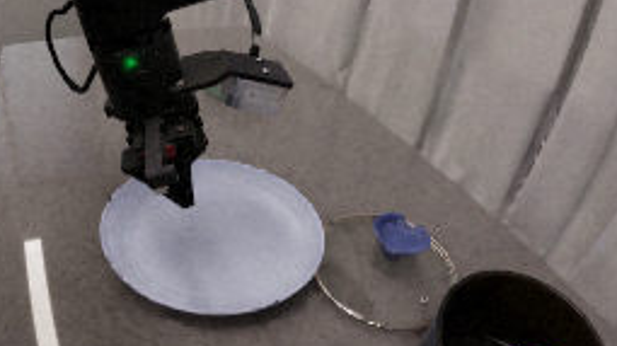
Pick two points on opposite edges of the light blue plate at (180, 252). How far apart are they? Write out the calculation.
Physical span ~ 22.4 cm
Opposite edges: (99, 237), (323, 237)
Span in pixels = 323 - 99 = 224 px
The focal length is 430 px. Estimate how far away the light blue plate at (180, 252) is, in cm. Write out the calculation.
Distance = focal length * physical span / span in pixels = 430 * 22.4 / 224 = 43.0 cm
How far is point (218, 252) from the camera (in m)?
0.420
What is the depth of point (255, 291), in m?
0.385
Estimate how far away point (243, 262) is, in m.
0.414
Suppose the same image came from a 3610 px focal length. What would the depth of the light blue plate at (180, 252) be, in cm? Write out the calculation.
Distance = focal length * physical span / span in pixels = 3610 * 22.4 / 224 = 361.0 cm
